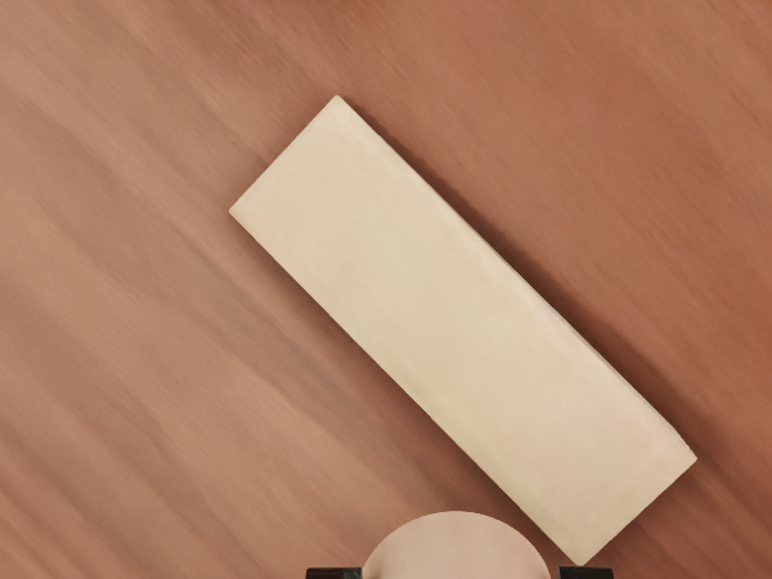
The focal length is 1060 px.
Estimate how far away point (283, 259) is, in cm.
19.3
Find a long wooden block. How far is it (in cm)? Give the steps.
Position in the image: (453, 315)
Edges: (284, 150), (640, 512)
Apparent size = √((640 − 284)² + (512 − 150)²) = 508 px
Real size ≈ 9.1 cm
Distance = focal length × real size / apparent size = 1060 × 9.1 / 508 = 19.0 cm
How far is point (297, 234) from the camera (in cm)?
19.3
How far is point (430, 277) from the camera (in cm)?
19.0
